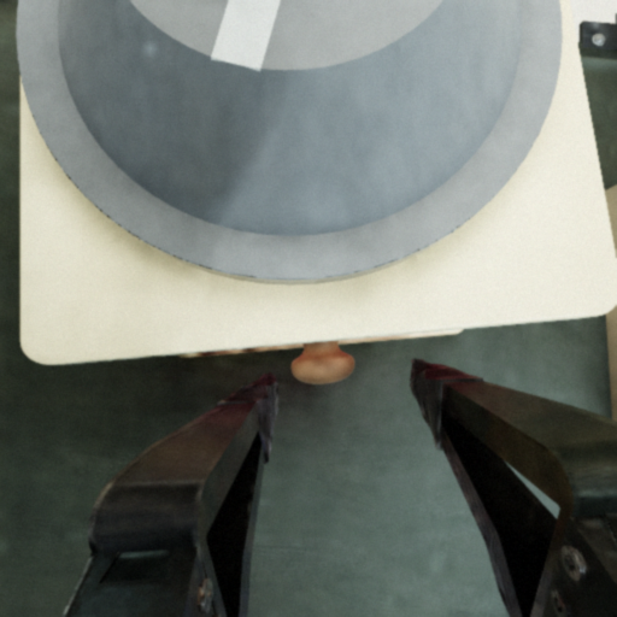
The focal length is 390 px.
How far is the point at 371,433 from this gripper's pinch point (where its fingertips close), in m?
0.071

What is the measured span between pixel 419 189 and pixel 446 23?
0.102ft

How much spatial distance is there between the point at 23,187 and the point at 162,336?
0.175 feet

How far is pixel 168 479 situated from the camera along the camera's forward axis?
7.2 centimetres

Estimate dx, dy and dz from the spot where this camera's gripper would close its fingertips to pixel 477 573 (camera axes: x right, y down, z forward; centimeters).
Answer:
(7.2, 10.7, 4.7)

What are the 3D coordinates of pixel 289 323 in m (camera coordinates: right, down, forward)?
(-0.005, 0.004, 0.095)

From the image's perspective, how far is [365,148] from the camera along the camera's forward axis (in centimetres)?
7.9

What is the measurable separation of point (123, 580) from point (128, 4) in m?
0.100

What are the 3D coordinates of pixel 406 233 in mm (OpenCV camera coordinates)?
(23, -18, 90)

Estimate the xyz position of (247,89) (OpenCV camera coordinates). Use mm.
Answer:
(-11, -40, 70)

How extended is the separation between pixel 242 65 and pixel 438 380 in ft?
0.313

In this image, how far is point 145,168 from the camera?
0.286 ft

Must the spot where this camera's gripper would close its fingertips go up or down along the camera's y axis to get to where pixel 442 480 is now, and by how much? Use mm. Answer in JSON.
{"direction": "down", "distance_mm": 63}

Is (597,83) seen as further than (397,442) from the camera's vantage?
Yes

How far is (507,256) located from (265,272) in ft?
0.202

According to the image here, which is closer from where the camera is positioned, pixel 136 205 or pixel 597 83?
pixel 136 205

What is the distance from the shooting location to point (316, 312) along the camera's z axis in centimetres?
9.6

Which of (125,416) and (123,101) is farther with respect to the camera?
(125,416)

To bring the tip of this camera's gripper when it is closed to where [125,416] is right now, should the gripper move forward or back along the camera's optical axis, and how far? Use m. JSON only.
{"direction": "forward", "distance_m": 0.054}

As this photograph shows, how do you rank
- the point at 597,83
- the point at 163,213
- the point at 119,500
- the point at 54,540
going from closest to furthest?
the point at 119,500 < the point at 163,213 < the point at 54,540 < the point at 597,83

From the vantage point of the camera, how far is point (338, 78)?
6.9 centimetres

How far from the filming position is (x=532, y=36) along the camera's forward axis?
9.7 cm

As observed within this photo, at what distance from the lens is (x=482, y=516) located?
0.332 ft

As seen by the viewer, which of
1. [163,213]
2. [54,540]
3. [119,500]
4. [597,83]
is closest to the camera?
[119,500]

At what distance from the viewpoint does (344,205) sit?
3.38 inches

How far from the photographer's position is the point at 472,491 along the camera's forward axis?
0.344 ft
